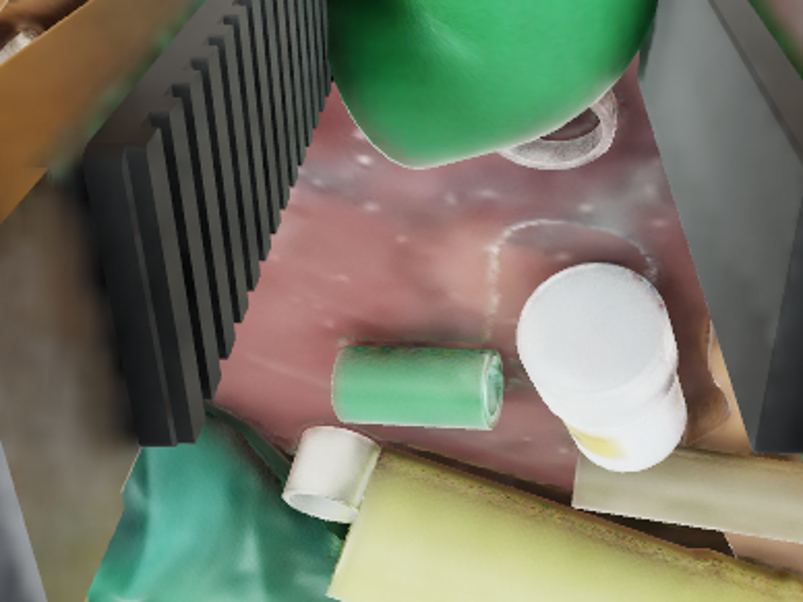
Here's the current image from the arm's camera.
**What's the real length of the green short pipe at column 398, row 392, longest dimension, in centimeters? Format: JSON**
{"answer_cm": 4.5}

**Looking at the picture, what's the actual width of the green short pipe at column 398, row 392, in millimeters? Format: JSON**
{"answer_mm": 20}

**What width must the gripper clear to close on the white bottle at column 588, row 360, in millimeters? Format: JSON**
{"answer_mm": 31}

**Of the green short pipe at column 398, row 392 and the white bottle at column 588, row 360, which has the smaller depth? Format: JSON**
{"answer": "white bottle"}

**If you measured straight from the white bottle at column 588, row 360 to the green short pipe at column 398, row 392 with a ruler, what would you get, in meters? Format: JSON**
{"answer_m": 0.068}

